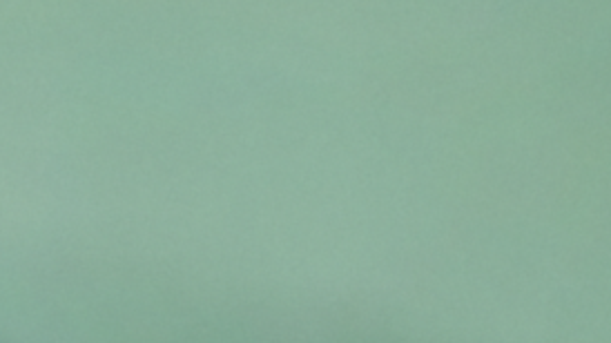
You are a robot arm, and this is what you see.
pixel column 464, row 94 depth from viewpoint - 21 cm
pixel column 554, row 326 distance to camera - 20 cm
distance camera to pixel column 132, row 110 - 20 cm
pixel column 587, row 83 camera distance - 21 cm
